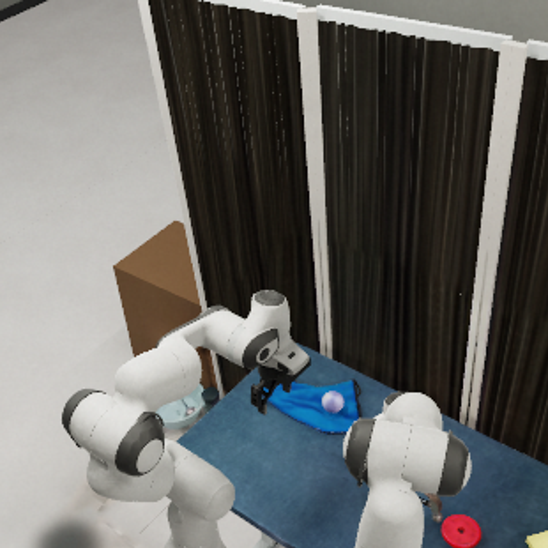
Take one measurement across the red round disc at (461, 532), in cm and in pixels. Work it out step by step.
Physical size ~ 9.3 cm
Opposite edges: (442, 532), (480, 532)
Apparent size = 480 - 442 = 38 px
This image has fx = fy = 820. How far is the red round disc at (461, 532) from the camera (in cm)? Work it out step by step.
Distance = focal length * physical size / apparent size = 820 * 9.3 / 38 = 200.7 cm
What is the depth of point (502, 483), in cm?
214.2
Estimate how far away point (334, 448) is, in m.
2.278
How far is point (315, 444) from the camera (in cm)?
229.3
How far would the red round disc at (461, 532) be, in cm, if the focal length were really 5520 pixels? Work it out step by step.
Distance = focal length * physical size / apparent size = 5520 * 9.3 / 38 = 1350.9 cm
